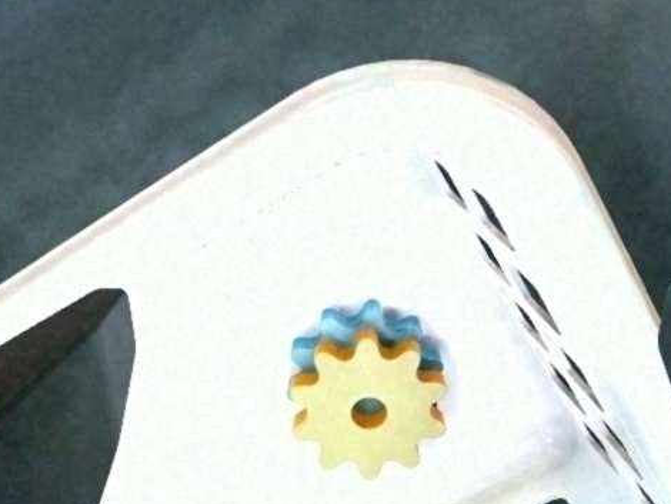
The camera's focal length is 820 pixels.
**Question:** Along the viewing direction, how far away is the blue wavy toy seen at (303, 349)? Round it. Reply in plain English.
**Answer:** It's roughly 28 cm from the lens.

**Question:** Along the viewing direction, how far away is the yellow toothed disc seen at (389, 371)? Round it. Reply in plain English.
**Answer:** It's roughly 27 cm from the lens.

**Question:** Along the viewing direction, how far away is the point at (157, 219)? Round it. Reply in plain English.
**Answer:** It's roughly 16 cm from the lens.

